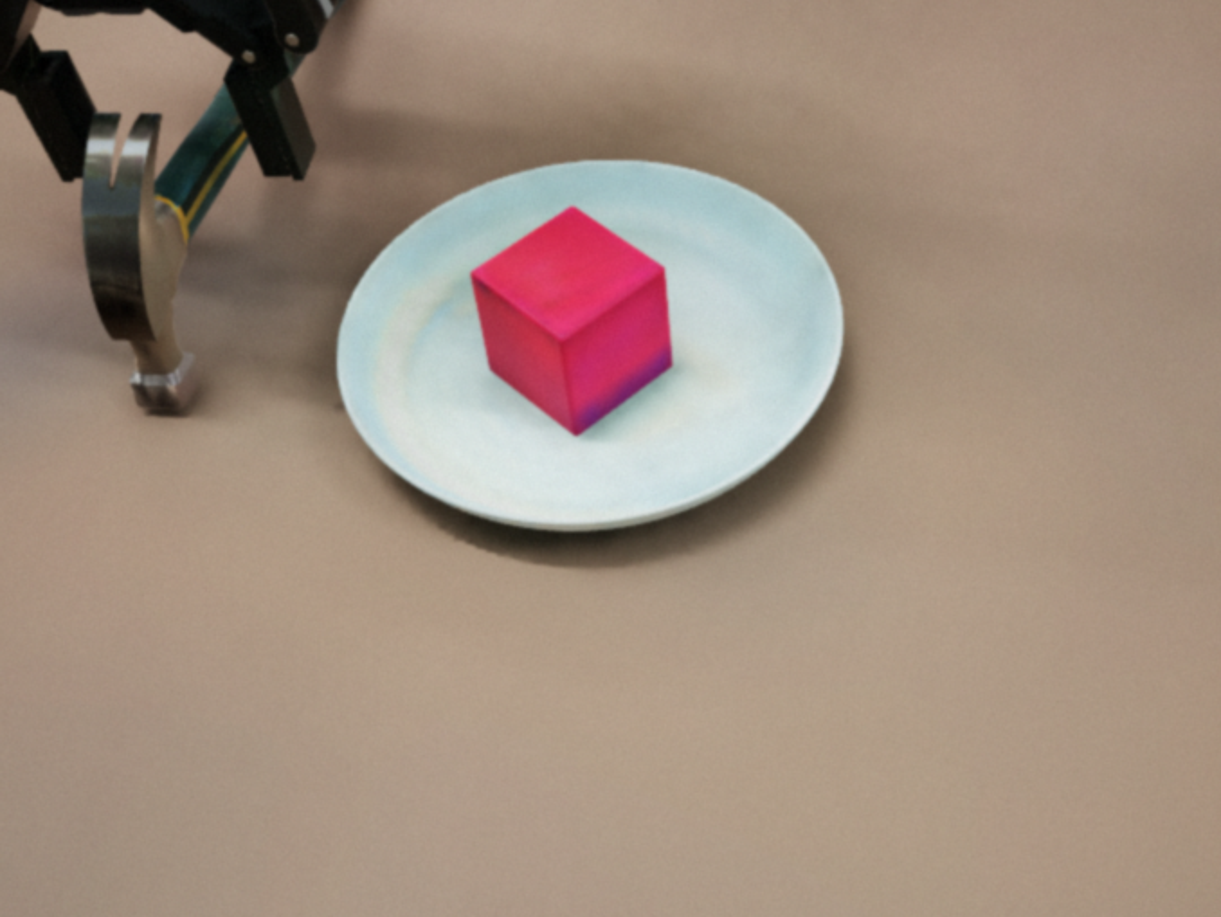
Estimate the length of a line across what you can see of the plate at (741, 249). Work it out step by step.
Real size ≈ 18.3 cm
Edge pixels: (337, 345), (841, 345)
Apparent size = 841 - 337 = 504 px
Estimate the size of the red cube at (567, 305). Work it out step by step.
Real size ≈ 6.9 cm
Edge pixels: (519, 239), (633, 395)
Apparent size = sqrt((633 - 519)^2 + (395 - 239)^2) = 193 px
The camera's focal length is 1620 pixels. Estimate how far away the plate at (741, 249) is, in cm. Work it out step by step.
Distance from the camera = focal length * real size / apparent size = 1620 * 18.3 / 504 = 58.8 cm
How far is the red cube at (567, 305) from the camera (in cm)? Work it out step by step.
Distance from the camera = focal length * real size / apparent size = 1620 * 6.9 / 193 = 57.9 cm
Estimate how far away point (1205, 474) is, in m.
0.555
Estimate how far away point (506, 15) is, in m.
0.756
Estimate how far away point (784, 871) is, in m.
0.467
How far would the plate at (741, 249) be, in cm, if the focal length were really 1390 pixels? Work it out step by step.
Distance from the camera = focal length * real size / apparent size = 1390 * 18.3 / 504 = 50.5 cm
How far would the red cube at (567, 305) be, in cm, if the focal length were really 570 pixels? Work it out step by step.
Distance from the camera = focal length * real size / apparent size = 570 * 6.9 / 193 = 20.4 cm
